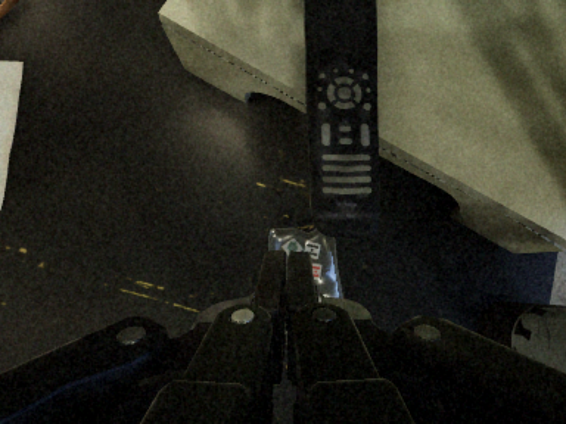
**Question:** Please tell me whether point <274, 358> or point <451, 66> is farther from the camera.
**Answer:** Point <451, 66>

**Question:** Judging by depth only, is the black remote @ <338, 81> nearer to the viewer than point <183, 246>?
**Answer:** Yes

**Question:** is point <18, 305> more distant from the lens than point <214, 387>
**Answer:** Yes

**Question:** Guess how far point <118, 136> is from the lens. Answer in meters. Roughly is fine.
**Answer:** 0.37m

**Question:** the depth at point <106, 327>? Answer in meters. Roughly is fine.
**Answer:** 0.06m

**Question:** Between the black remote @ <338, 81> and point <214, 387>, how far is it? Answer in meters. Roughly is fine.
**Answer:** 0.26m

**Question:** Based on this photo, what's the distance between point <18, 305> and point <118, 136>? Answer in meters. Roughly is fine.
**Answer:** 0.20m

